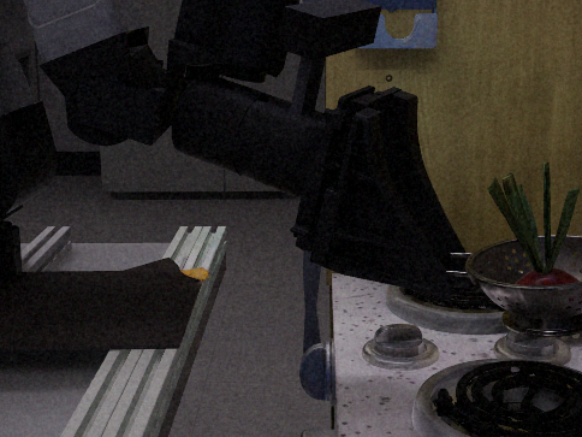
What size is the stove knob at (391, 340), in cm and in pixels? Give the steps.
True span ~ 3.6 cm
Edge pixels: (373, 340), (423, 340)
Apparent span = 423 - 373 = 50 px
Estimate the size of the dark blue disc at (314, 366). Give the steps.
True span ~ 4.5 cm
Edge pixels: (314, 344), (314, 398)
Apparent span = 398 - 344 = 54 px
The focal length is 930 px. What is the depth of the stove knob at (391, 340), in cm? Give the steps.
Depth = focal length * true span / apparent span = 930 * 3.6 / 50 = 67.0 cm
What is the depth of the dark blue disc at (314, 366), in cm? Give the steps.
Depth = focal length * true span / apparent span = 930 * 4.5 / 54 = 77.5 cm
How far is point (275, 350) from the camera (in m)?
2.14
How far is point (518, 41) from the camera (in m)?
0.80
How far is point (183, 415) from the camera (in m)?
1.83
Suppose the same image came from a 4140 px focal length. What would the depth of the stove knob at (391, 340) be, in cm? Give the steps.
Depth = focal length * true span / apparent span = 4140 * 3.6 / 50 = 298.1 cm
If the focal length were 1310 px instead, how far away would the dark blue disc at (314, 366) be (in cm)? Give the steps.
Depth = focal length * true span / apparent span = 1310 * 4.5 / 54 = 109.2 cm
